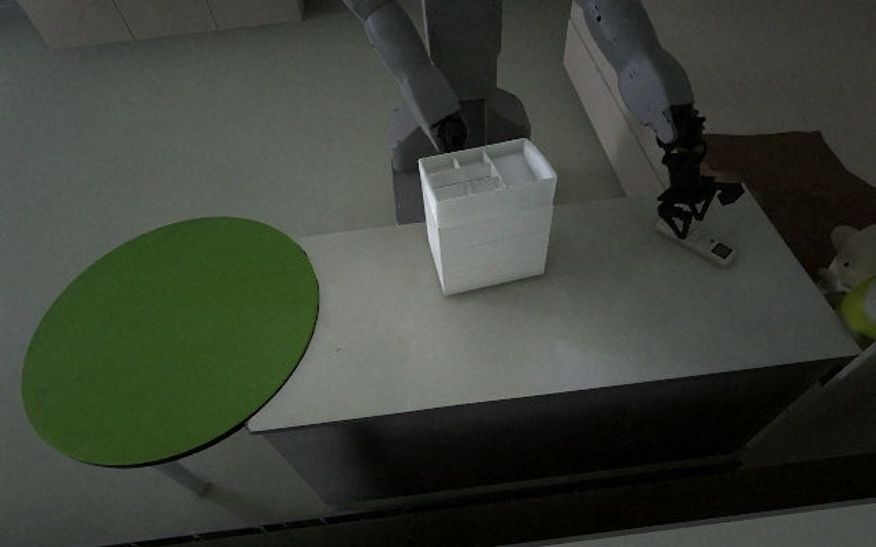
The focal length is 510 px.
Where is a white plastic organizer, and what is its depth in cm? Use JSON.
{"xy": [508, 208], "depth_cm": 91.0}
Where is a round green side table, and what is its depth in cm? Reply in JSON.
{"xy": [121, 356], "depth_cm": 103.3}
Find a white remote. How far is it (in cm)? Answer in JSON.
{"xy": [706, 242], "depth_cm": 108.9}
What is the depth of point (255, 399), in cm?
95.4
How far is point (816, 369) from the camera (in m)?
0.990
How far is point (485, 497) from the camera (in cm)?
128.7
